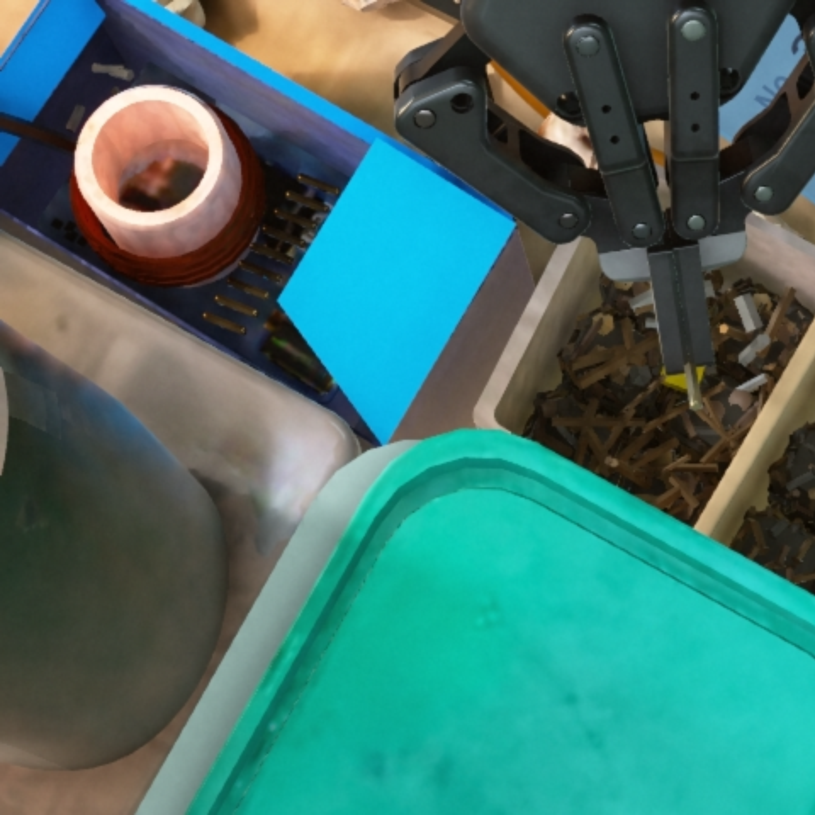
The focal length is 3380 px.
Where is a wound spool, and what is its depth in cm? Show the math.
Pixel: (184, 209)
Opposite edges: (148, 284), (187, 91)
Span in pixels = √((187 - 148)² + (284 - 91)²) = 197 px
Real span ≈ 5.6 cm
Distance from the camera = focal length × real span / span in pixels = 3380 × 5.6 / 197 = 96.1 cm
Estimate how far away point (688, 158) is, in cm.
83.5
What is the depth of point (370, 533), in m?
0.767
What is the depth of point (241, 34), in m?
1.023
